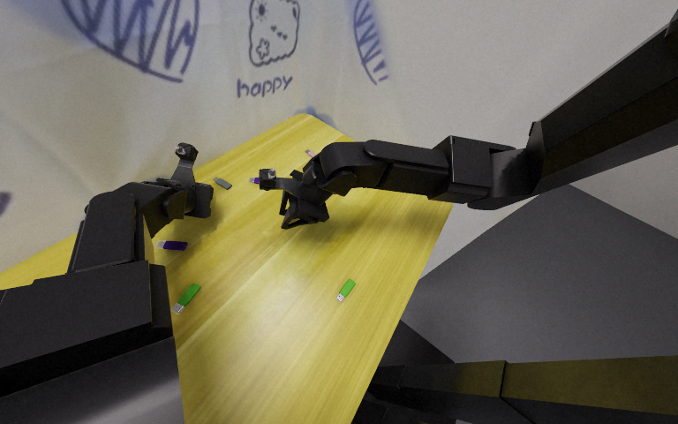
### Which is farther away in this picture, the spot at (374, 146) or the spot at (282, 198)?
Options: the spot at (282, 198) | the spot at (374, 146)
the spot at (282, 198)

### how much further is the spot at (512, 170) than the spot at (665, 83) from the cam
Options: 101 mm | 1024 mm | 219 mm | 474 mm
219 mm

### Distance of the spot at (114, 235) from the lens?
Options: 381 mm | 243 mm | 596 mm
243 mm

